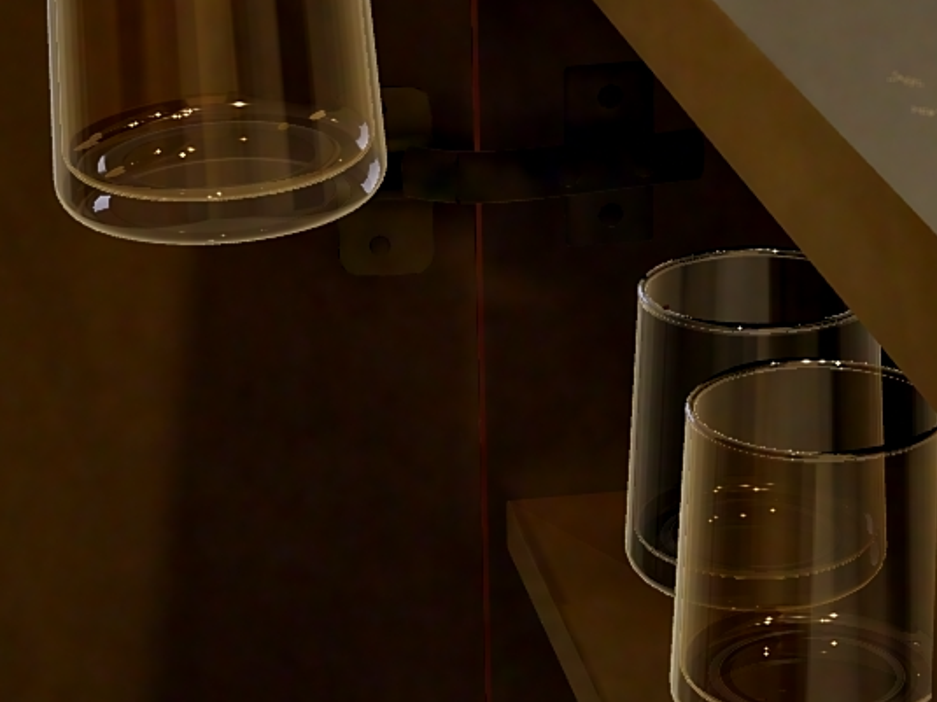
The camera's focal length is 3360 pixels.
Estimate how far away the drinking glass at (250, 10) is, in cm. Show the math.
True size ≈ 7.3 cm
Opposite edges: (47, 23), (369, 4)
Size in the image = √((369 − 47)² + (23 − 4)²) = 323 px
Distance = focal length × true size ÷ size in the image = 3360 × 7.3 ÷ 323 = 75.9 cm
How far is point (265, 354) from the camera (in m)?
1.06
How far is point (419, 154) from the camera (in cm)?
101.9
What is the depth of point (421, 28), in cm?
101.8
